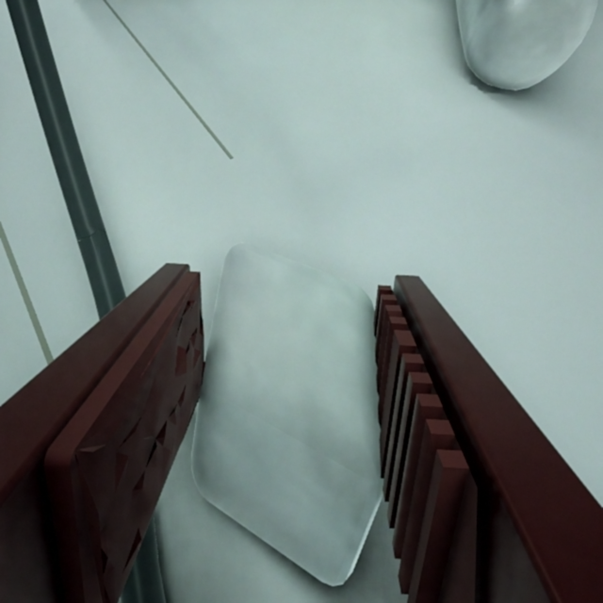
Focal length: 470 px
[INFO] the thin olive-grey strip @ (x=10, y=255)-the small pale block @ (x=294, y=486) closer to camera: the small pale block
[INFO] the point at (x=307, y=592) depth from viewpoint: 7.6 centimetres
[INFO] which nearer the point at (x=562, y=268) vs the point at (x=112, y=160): the point at (x=562, y=268)
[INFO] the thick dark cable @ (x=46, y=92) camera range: 9.9 centimetres
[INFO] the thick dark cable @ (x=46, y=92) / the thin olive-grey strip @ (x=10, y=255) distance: 4.1 centimetres
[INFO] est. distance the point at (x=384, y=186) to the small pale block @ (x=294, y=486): 9.1 centimetres
